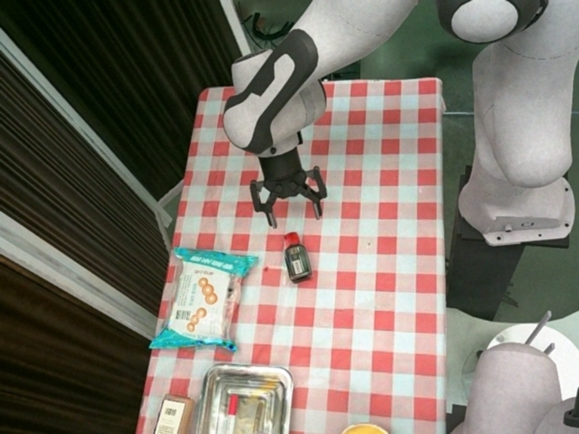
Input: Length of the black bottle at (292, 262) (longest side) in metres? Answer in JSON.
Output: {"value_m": 0.08}
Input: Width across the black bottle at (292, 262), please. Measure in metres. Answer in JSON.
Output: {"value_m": 0.05}
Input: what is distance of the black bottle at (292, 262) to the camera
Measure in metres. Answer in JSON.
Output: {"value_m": 1.22}
